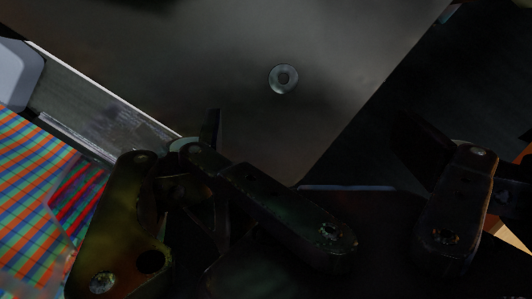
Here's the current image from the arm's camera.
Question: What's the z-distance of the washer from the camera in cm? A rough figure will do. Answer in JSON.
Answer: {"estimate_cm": 20}

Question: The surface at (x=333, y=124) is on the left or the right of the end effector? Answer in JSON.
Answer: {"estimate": "right"}

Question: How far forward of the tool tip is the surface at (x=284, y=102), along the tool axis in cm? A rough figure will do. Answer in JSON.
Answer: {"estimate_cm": 3}

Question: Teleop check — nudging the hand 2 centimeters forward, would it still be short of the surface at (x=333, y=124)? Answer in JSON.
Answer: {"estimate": true}

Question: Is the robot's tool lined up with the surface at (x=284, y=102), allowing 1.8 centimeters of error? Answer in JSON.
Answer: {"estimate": true}

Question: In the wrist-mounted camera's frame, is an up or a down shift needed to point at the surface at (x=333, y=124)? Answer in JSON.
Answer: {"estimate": "down"}

